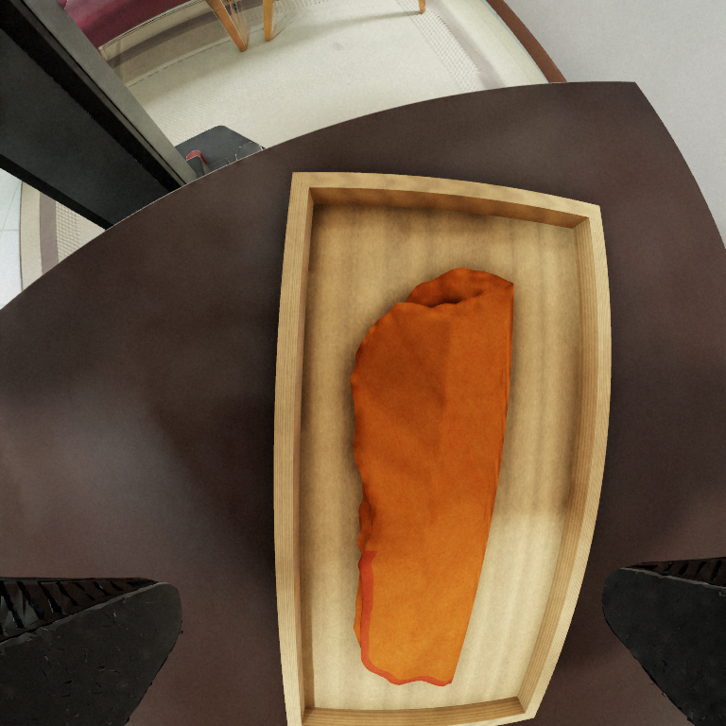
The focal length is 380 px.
<question>Can you tell how far point (206, 722) is from the camera, in mm? Return JSON.</question>
<answer>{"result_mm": 164}</answer>
<question>What is the distance between the wooden tray wall at (600, 325) and the orange cloth at (406, 599), measured point to point, in mm? Return JSON.</question>
<answer>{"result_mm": 155}</answer>
<question>Work out how far the wooden tray wall at (600, 325) is from the camera's viewpoint. [mm] Return JSON.</question>
<answer>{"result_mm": 149}</answer>
<question>What's the z-distance of the orange cloth at (406, 599) from the camera, in mm? Return JSON.</question>
<answer>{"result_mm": 149}</answer>
